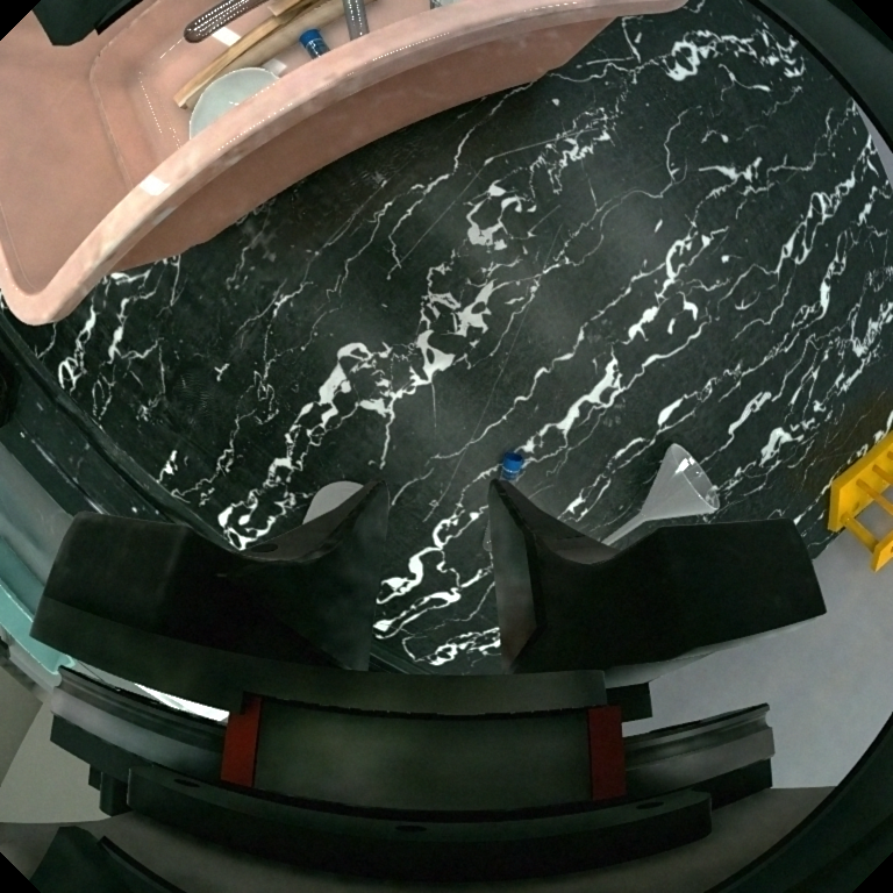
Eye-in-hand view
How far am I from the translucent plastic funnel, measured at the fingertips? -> around 7.8 inches
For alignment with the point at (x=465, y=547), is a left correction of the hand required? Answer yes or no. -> no
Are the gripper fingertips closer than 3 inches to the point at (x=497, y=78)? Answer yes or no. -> no
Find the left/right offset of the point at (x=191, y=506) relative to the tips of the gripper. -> left 8.6 inches
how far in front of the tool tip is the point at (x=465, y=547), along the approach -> around 2.4 inches
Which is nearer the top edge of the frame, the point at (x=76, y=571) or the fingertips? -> the fingertips
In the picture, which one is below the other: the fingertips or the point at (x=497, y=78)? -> the fingertips
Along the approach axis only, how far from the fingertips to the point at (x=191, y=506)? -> around 2.7 inches
